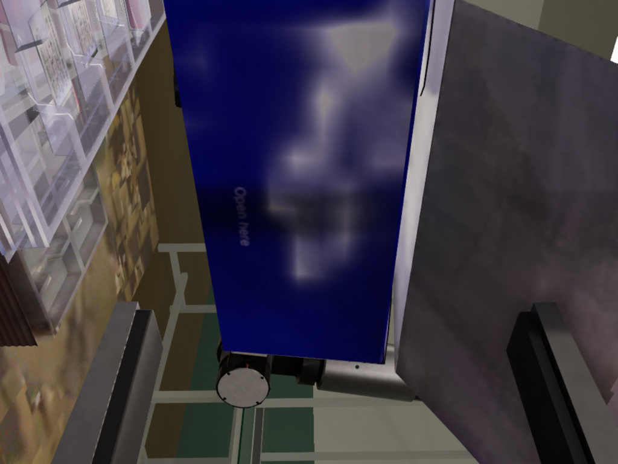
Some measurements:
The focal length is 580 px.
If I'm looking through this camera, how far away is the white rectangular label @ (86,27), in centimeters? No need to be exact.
Looks like 50 cm.
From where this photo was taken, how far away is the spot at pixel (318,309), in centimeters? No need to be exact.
That's 18 cm.
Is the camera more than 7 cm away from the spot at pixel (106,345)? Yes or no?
yes
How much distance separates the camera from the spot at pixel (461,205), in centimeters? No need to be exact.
The camera is 13 cm from the spot at pixel (461,205).
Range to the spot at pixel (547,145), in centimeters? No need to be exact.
Its depth is about 11 cm.
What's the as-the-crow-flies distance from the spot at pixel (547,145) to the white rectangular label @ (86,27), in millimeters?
485 mm
